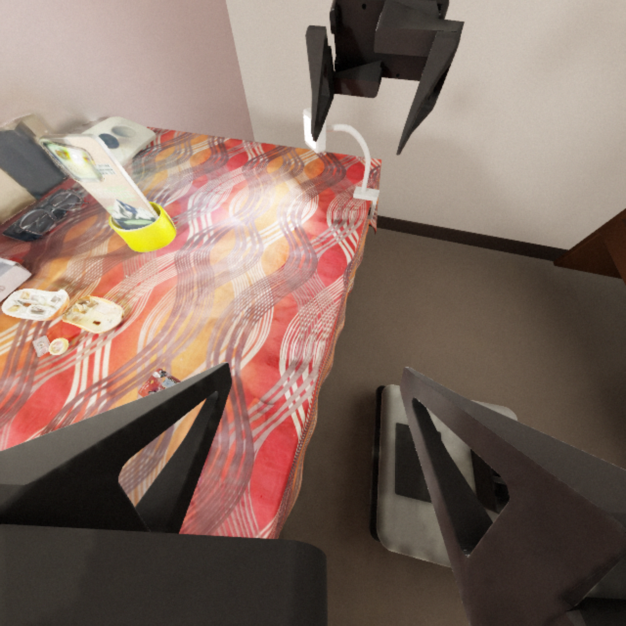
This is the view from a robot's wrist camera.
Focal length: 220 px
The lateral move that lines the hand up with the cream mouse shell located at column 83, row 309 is 38.4 centimeters to the left.
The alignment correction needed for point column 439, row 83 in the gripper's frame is 11.6 centimeters to the right and 19.2 centimeters up.
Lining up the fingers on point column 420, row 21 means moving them 8.3 centimeters to the right and 22.4 centimeters up.
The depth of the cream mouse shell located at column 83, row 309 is 35.2 centimeters.
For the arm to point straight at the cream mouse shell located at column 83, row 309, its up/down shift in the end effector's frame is 6.7 centimeters down.
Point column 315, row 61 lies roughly 28.8 centimeters from the fingertips.
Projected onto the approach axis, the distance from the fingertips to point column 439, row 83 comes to 20.4 centimeters.
